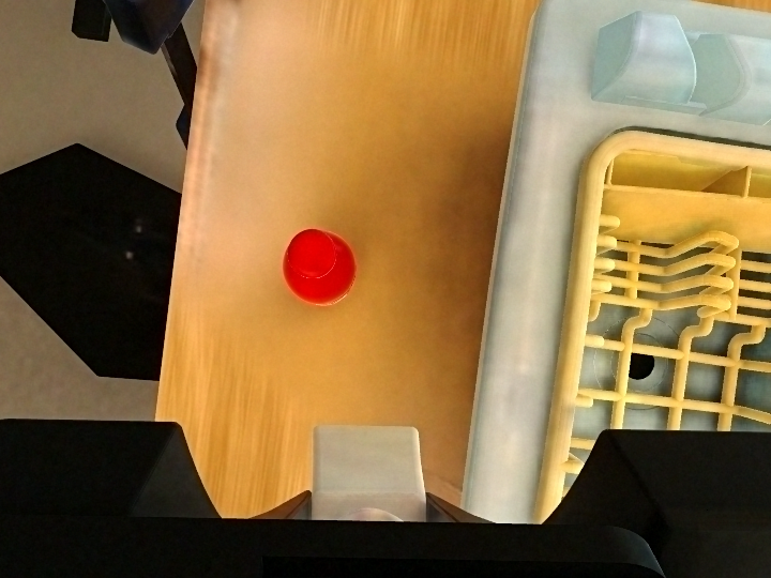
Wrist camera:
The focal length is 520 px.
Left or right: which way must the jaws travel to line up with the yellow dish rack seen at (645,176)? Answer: right
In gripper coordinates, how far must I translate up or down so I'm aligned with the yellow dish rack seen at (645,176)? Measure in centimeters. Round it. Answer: up: 6
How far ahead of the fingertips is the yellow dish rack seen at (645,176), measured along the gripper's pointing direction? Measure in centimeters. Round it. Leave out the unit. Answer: 12
